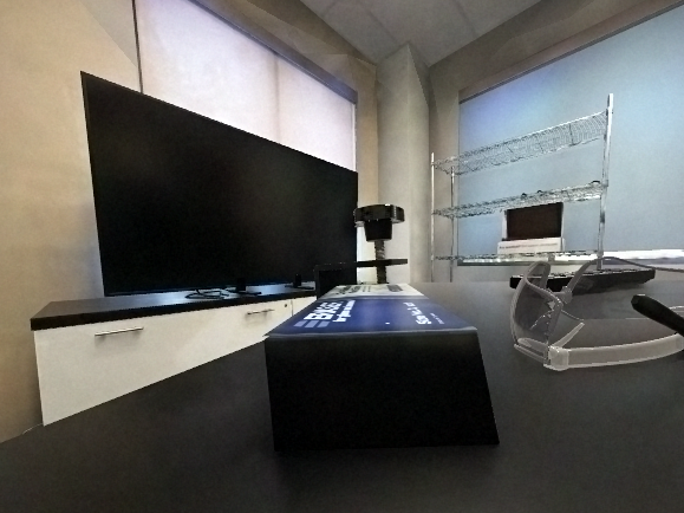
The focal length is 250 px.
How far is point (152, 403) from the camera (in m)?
0.085
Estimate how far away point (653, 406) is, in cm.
7.3
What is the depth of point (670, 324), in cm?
9.8
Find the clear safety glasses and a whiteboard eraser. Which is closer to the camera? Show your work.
Clear safety glasses: pixel (603, 294), depth ≈ 17.3 cm
Whiteboard eraser: pixel (385, 365), depth ≈ 5.7 cm
Compare the depths: 5.7 < 17.3
Closer: whiteboard eraser
